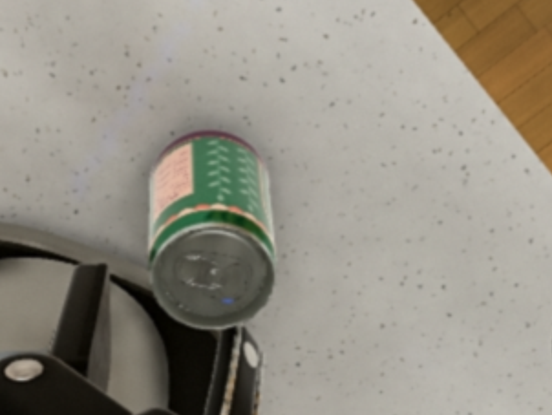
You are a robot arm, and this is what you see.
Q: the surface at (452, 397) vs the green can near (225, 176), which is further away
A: the surface at (452, 397)
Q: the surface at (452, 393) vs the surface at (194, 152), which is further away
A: the surface at (452, 393)
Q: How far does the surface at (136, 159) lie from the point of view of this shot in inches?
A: 16 inches
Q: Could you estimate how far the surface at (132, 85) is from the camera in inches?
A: 16 inches
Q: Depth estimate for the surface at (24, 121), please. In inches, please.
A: 16 inches
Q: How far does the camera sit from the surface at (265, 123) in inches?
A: 16 inches
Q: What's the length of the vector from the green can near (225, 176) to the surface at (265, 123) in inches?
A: 2 inches
